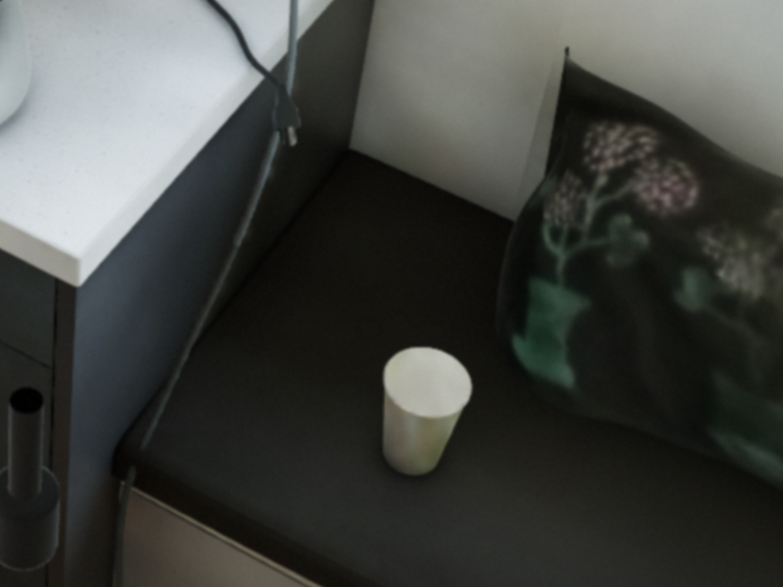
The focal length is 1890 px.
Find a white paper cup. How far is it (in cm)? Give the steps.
Location: (427, 427)
Endpoints: (426, 347), (426, 473)
Span in pixels = 473 - 347 = 126 px
Real span ~ 13.3 cm
Depth = focal length * real span / span in pixels = 1890 * 13.3 / 126 = 199.5 cm
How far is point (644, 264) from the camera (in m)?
1.927
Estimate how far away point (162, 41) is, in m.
1.840
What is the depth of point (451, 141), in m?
2.225
